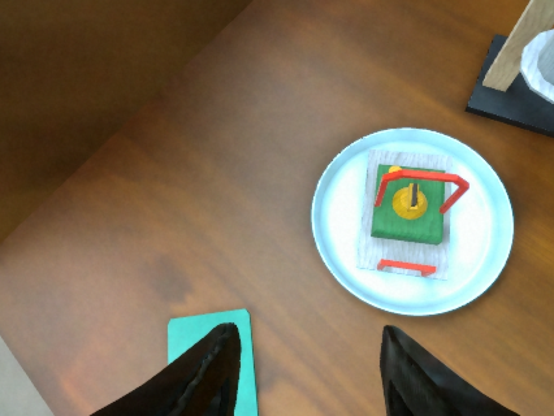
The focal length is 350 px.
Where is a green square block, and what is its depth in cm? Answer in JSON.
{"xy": [418, 209], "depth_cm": 31.6}
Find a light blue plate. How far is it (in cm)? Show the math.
Position in the image: (468, 258)
Opposite edges: (312, 222), (513, 222)
Size in the image = 513 - 312 = 201 px
Physical size ≈ 18.7 cm
Depth = focal length × physical size / size in the image = 350 × 18.7 / 201 = 32.6 cm
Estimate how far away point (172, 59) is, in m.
0.43
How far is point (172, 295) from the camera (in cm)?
36.2
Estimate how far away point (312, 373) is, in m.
0.32
